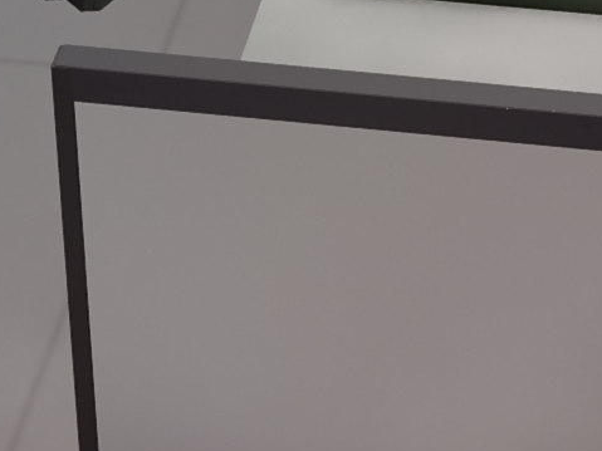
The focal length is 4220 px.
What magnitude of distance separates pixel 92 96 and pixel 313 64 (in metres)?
0.614

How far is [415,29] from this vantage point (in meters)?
3.297

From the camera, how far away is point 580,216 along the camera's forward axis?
8.684 feet

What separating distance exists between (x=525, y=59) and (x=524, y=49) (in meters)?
0.014

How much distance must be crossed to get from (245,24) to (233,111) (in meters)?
1.989

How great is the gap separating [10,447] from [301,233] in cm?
140.4

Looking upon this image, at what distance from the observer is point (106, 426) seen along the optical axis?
2827 mm

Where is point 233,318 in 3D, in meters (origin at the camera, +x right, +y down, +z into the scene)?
(-0.044, 0.061, 2.750)

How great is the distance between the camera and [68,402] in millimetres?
4111

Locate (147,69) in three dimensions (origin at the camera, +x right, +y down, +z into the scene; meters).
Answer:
(-0.096, -0.098, 2.650)

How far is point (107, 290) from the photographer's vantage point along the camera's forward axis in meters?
2.757

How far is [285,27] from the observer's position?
10.839ft

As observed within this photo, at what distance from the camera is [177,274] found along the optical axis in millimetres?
2737

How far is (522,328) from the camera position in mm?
2709

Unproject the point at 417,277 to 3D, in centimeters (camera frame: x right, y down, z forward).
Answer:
(7.5, 3.3, 270.0)

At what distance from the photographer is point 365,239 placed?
269.1cm
